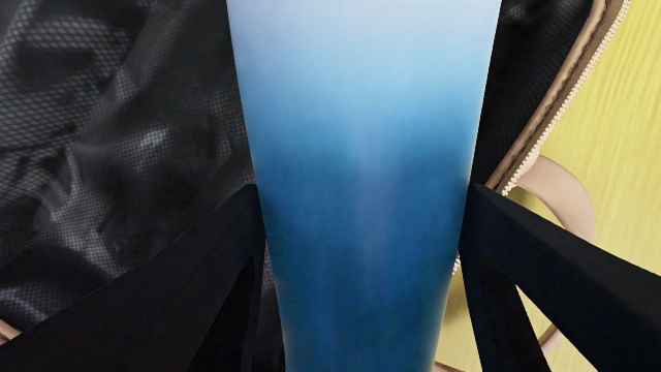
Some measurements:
Point (308,13) lies at roughly seven centimetres from the camera.
By my estimate, point (186,90) is twenty-four centimetres from the camera.
Seen from the camera, point (224,0) lies at a depth of twenty-four centimetres.
The camera sees point (211,130) at a depth of twenty-four centimetres.
Along the camera's viewing axis, point (196,172) is twenty-four centimetres out.
The range from the camera to point (174,206) is twenty-four centimetres.
A string stretched from point (196,172) to point (186,90) would measure five centimetres.
In this image, the depth of point (156,167) is roughly twenty-four centimetres.
